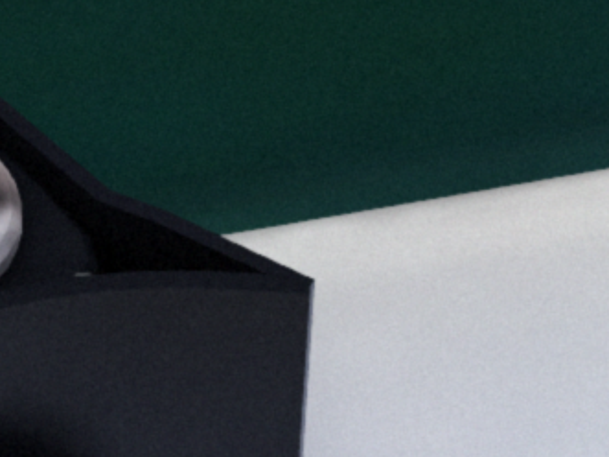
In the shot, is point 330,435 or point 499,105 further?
point 499,105

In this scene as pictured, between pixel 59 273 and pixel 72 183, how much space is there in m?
0.011

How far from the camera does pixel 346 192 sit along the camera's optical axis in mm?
612

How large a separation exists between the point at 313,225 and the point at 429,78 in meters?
0.033

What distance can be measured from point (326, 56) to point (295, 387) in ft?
0.360

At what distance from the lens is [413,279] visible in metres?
0.597

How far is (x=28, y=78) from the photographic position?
0.623 m

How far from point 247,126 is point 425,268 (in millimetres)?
34

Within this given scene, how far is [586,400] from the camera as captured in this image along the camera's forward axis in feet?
1.921

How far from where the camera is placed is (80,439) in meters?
0.528

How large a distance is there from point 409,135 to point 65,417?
0.106 metres

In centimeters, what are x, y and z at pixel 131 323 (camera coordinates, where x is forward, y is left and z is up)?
(51.7, 1.8, -1.0)

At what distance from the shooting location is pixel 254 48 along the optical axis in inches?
24.74

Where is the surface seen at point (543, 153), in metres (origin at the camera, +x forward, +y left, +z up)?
(0.618, -0.029, 0.009)

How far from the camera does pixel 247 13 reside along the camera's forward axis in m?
0.633

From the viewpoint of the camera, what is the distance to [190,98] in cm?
62.2

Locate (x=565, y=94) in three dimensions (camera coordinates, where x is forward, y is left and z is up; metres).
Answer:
(0.625, -0.032, 0.017)

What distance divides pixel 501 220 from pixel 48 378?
0.100 metres

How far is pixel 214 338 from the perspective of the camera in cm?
51.9
